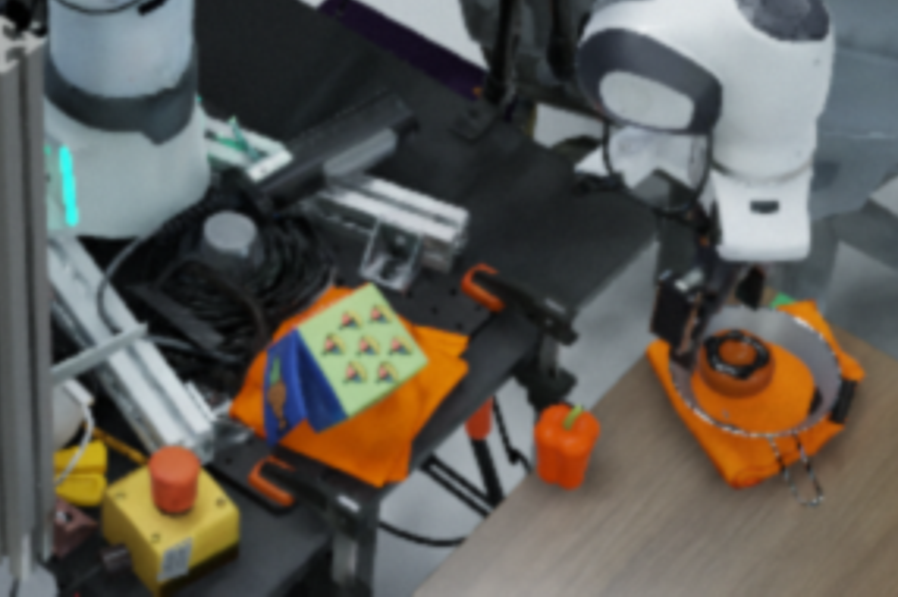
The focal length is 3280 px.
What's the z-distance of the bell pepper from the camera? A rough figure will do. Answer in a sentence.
The photo places the bell pepper at a depth of 2.5 metres.
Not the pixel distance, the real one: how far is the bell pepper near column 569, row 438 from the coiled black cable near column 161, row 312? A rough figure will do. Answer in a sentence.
In the real scene, the bell pepper near column 569, row 438 and the coiled black cable near column 161, row 312 are separated by 0.3 metres, point to point.
